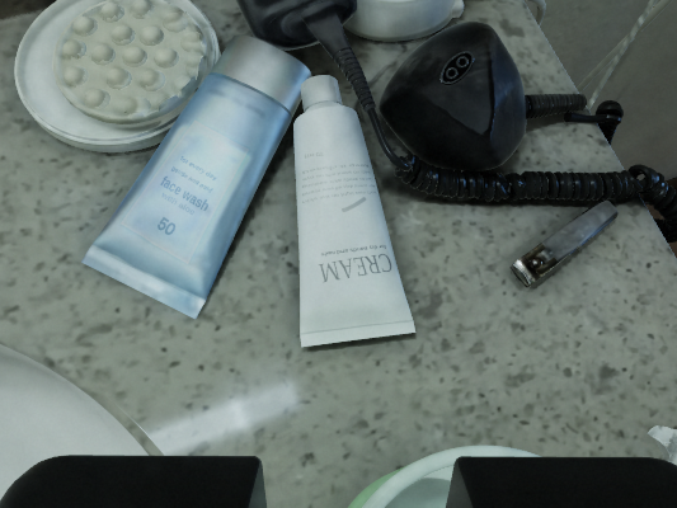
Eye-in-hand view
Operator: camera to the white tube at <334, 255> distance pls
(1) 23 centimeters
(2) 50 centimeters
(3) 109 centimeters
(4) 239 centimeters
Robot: (1) 23 centimeters
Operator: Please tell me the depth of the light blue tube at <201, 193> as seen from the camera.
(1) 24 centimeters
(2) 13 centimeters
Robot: (1) 24 centimeters
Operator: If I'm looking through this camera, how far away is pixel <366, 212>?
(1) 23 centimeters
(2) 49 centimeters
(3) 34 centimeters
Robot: (1) 23 centimeters
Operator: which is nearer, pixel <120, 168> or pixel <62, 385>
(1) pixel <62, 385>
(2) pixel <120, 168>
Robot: (2) pixel <120, 168>
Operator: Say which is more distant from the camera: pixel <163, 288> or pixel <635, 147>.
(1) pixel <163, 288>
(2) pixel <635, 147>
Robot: (2) pixel <635, 147>
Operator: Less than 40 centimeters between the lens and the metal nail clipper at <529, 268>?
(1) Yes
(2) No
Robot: (1) Yes
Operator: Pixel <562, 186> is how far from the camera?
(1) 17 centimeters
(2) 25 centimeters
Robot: (2) 25 centimeters
